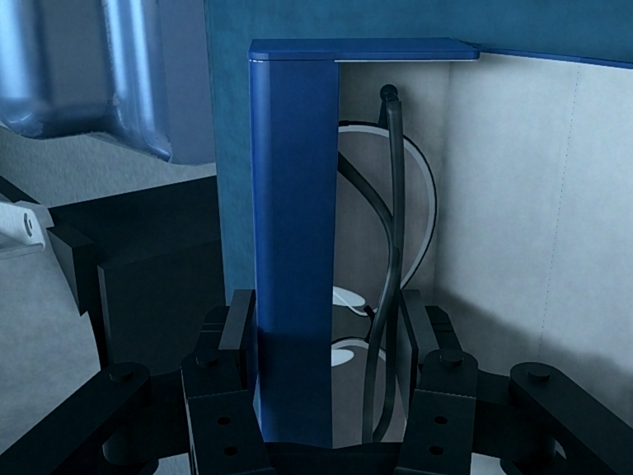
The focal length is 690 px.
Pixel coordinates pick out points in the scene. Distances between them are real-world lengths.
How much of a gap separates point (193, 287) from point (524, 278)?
0.332 metres

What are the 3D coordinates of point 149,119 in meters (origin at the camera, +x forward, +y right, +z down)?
(0.440, -0.106, -0.075)

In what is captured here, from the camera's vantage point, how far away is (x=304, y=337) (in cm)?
17.7

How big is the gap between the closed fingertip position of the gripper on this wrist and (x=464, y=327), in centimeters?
4.0

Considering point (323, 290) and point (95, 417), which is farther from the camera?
point (323, 290)

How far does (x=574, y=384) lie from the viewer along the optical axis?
0.486 ft

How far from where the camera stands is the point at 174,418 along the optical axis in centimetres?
15.2

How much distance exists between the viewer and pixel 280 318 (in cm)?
17.3

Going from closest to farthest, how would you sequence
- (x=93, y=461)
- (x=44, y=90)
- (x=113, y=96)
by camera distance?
1. (x=93, y=461)
2. (x=44, y=90)
3. (x=113, y=96)

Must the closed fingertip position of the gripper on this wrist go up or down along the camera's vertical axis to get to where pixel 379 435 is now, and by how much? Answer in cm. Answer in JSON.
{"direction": "down", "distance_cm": 3.3}

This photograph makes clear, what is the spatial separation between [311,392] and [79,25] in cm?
32.7

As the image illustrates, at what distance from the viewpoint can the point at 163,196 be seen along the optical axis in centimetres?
57.0

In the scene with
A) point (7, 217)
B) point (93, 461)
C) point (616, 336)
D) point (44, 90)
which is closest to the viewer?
point (93, 461)

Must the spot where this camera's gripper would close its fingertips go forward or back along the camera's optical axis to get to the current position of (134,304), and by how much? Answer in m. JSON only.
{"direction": "forward", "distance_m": 0.255}

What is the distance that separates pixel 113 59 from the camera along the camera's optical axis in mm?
438

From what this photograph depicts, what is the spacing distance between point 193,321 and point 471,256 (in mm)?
328

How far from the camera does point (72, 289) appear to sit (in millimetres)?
441

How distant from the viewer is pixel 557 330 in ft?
0.568

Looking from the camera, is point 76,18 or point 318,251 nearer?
point 318,251

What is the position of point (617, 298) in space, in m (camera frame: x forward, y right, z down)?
(0.157, 0.068, 0.014)

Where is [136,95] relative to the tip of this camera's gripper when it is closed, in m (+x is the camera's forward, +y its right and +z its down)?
(0.242, -0.117, -0.116)

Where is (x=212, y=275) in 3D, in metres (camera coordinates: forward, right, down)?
(0.486, -0.073, 0.026)

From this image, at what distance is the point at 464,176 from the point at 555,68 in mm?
39

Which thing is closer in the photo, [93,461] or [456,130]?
[93,461]

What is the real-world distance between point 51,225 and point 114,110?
88 mm

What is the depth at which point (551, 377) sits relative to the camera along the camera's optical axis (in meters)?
0.151

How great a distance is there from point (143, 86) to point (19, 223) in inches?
5.72
